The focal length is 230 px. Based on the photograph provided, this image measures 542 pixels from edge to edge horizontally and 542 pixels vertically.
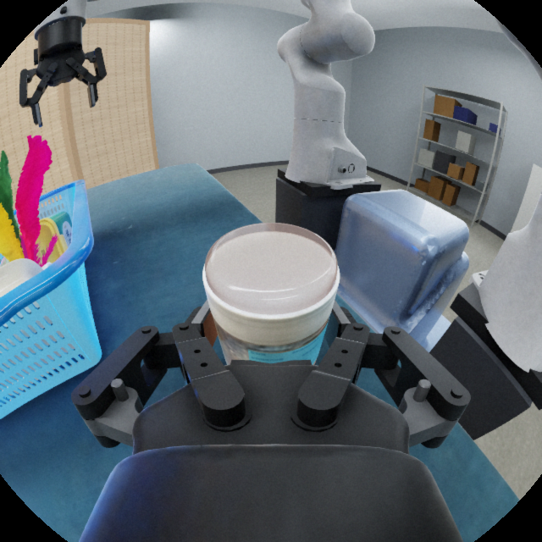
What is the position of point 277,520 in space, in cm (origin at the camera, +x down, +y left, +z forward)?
(2.5, -0.1, 1.4)

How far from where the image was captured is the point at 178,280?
241 millimetres

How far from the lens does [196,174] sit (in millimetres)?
604

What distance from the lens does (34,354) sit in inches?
3.66

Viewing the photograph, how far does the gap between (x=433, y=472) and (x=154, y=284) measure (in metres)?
0.303

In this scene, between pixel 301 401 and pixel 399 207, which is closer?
pixel 301 401

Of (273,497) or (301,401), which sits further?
(301,401)

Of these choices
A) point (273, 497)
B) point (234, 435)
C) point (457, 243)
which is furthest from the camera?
point (457, 243)

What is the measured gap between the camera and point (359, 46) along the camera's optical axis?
0.820 ft

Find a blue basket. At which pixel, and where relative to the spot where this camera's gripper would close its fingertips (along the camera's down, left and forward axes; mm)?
(69, 290), offset (-16, 123, -47)

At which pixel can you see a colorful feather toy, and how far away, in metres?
[12,237], 0.119 metres

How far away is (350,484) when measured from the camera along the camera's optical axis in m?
0.018

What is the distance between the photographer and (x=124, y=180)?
63.6 cm

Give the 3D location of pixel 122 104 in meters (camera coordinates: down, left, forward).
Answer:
(-0.914, 0.816, 0.865)

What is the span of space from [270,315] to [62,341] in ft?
0.485

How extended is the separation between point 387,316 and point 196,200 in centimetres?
42.0

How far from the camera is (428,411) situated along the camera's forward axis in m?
0.057

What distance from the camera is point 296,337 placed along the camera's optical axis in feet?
0.322

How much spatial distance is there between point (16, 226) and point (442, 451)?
0.421 metres
